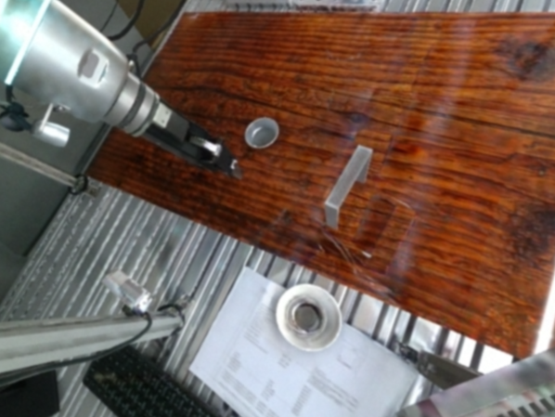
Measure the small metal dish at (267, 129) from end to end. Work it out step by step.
Real span ≈ 7.4 cm
Opposite edges: (245, 133), (278, 133)
Apparent span = 278 − 245 = 33 px
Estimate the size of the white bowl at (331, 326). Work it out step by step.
Real span ≈ 10.1 cm
Opposite edges: (276, 317), (341, 317)
Apparent span = 341 − 276 = 65 px
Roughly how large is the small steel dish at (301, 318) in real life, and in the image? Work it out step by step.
Real span ≈ 6.5 cm
Opposite edges: (291, 331), (320, 303)
Apparent span = √((320 − 291)² + (331 − 303)²) = 40 px
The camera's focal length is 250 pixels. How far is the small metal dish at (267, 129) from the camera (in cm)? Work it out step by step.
Distance from the camera = focal length × real span ÷ apparent span = 250 × 7.4 ÷ 33 = 56.1 cm
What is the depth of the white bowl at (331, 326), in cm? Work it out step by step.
Distance from the camera = focal length × real span ÷ apparent span = 250 × 10.1 ÷ 65 = 38.8 cm
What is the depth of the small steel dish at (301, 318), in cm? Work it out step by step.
Distance from the camera = focal length × real span ÷ apparent span = 250 × 6.5 ÷ 40 = 40.6 cm
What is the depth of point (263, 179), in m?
0.54
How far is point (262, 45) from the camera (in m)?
0.66
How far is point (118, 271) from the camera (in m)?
0.36
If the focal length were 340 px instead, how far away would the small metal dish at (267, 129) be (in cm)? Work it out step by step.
Distance from the camera = focal length × real span ÷ apparent span = 340 × 7.4 ÷ 33 = 76.2 cm
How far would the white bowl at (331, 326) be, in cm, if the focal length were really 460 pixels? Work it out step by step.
Distance from the camera = focal length × real span ÷ apparent span = 460 × 10.1 ÷ 65 = 71.5 cm
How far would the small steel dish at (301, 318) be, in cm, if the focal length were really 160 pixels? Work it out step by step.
Distance from the camera = focal length × real span ÷ apparent span = 160 × 6.5 ÷ 40 = 26.0 cm
